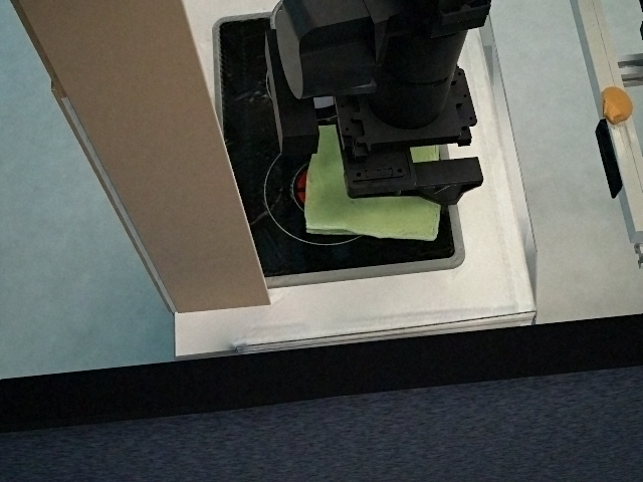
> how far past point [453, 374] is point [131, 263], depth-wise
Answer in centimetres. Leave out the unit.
102.7
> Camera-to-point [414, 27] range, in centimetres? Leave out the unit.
61.2
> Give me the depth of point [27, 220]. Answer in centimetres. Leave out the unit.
162.9
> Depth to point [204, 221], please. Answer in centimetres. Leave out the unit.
65.4
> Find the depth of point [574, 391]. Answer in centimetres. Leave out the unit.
59.4
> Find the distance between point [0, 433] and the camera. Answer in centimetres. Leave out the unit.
57.0
